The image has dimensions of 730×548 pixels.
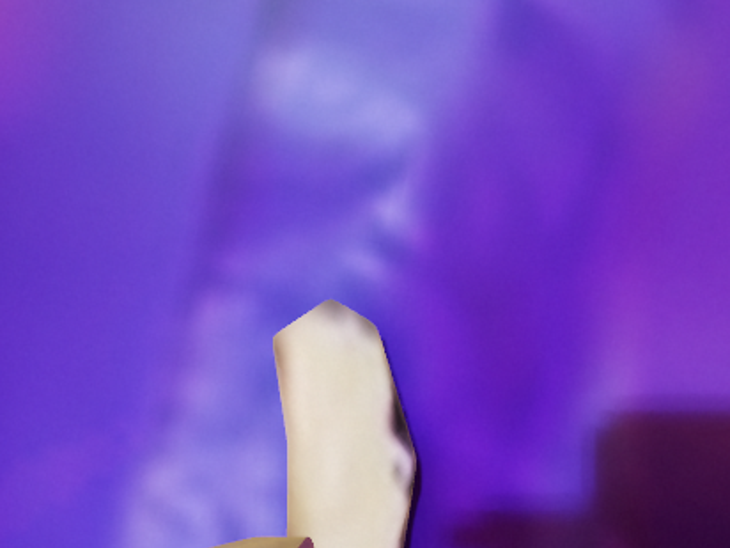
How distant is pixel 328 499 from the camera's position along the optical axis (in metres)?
0.124

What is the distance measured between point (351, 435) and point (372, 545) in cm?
1.3

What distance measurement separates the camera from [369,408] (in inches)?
4.87

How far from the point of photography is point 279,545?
89 millimetres

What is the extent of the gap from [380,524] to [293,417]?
0.017 m

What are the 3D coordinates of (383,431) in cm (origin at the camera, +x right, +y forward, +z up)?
(0.2, 12.4, -1.9)

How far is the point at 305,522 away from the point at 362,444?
12 mm

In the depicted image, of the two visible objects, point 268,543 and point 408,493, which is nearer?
point 268,543

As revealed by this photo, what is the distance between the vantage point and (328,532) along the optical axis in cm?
12.4

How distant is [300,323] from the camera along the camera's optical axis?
0.417 ft

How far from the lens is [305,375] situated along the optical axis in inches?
4.90

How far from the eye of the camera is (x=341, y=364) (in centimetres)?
12.3

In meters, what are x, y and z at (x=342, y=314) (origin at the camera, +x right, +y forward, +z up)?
(-0.003, 0.126, -0.005)

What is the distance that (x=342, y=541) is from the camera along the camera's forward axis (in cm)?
12.3

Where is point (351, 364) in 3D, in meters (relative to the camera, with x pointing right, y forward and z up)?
(-0.002, 0.124, -0.011)

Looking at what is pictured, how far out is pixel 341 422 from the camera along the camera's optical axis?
124 mm
